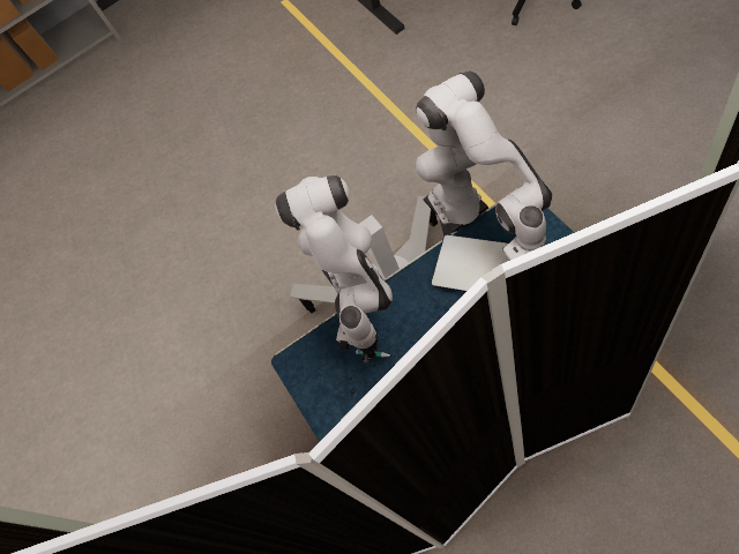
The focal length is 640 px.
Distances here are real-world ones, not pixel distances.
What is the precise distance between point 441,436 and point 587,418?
3.537 ft

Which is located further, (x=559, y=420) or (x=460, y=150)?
(x=559, y=420)

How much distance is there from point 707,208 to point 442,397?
66.5cm

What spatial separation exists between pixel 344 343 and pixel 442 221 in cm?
67.8

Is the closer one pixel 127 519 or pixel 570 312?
pixel 127 519

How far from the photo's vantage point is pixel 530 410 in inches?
81.52

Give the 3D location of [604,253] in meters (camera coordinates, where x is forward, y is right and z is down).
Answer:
(1.271, 0.468, -0.047)

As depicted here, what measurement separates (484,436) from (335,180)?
896 millimetres

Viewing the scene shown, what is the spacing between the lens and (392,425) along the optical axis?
1.291 metres

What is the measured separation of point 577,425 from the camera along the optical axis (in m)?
2.499

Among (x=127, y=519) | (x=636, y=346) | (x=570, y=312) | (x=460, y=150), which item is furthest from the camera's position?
(x=460, y=150)

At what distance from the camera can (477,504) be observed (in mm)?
2611

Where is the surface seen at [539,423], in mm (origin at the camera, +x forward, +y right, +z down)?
(2257, 603, 517)

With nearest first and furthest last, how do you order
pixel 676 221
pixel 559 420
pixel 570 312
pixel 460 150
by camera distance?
pixel 676 221 < pixel 570 312 < pixel 460 150 < pixel 559 420

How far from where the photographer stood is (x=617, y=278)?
4.592ft

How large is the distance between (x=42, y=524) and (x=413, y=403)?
163.9 centimetres

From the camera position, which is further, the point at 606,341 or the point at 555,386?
the point at 555,386

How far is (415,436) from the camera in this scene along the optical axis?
1.449 m

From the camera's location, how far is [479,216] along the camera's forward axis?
2489mm

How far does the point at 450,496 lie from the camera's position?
213.9 centimetres

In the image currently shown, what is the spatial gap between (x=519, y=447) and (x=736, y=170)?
1519 mm

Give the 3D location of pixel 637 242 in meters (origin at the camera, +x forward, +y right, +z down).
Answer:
(1.282, 0.540, -0.068)

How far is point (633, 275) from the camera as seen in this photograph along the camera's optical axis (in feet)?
4.641
